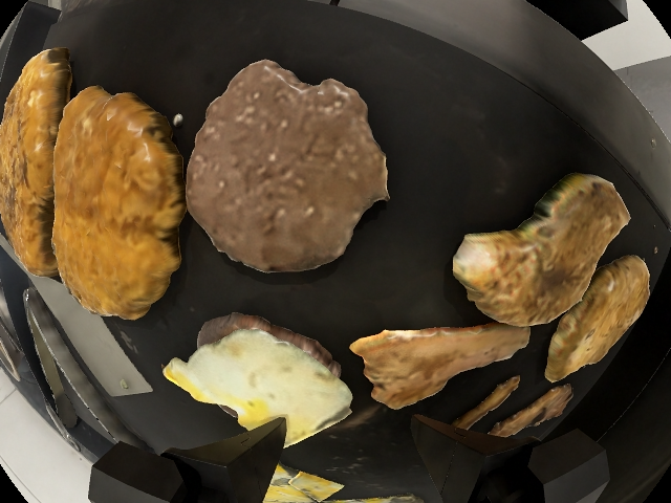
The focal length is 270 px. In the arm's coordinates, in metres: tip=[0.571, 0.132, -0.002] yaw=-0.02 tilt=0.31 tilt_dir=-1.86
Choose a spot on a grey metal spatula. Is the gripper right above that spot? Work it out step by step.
Grey metal spatula: pixel (118, 383)
Spot straight below the gripper: (351, 388)
Gap right in the image ≈ -0.233 m
Gap up in the image ≈ -0.054 m
Image right, in the arm's axes = (cos(yaw), sin(yaw)) = (cos(-0.02), sin(-0.02)) = (1.000, -0.020)
Image up, in the arm's axes = (-sin(yaw), cos(yaw)) = (0.020, 1.000)
Move = gap right × image right + gap up × image up = -0.233 × (1.000, -0.020) + (-0.054) × (0.020, 1.000) = (-0.234, -0.049) m
Target = tip + move = (0.571, 0.132) + (-0.234, -0.049) = (0.337, 0.083) m
Length of the move = √((-0.234)² + (-0.049)²) = 0.239 m
Lined up (within 0.02 m)? 0.239 ≥ 0.02, so no
